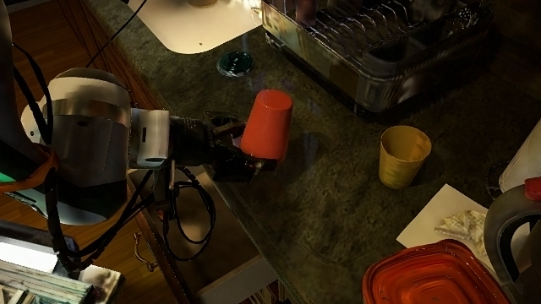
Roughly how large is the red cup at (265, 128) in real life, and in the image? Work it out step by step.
Real size ≈ 10.4 cm
Opposite edges: (262, 157), (271, 89)
Apparent size = √((271 − 262)² + (157 − 89)²) = 69 px
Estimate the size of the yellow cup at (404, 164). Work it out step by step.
Real size ≈ 10.3 cm
Opposite edges: (403, 188), (406, 126)
Apparent size = √((406 − 403)² + (188 − 126)²) = 62 px
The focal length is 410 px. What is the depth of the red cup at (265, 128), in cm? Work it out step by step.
Distance = focal length × real size ÷ apparent size = 410 × 10.4 ÷ 69 = 61.8 cm
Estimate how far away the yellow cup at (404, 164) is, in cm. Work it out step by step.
Distance = focal length × real size ÷ apparent size = 410 × 10.3 ÷ 62 = 68.1 cm
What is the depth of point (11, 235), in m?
0.754
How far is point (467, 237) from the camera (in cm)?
62.3
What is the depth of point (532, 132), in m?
0.588
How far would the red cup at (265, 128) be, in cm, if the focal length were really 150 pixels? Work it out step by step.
Distance = focal length × real size ÷ apparent size = 150 × 10.4 ÷ 69 = 22.6 cm
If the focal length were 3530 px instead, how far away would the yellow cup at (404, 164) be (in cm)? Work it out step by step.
Distance = focal length × real size ÷ apparent size = 3530 × 10.3 ÷ 62 = 586.4 cm
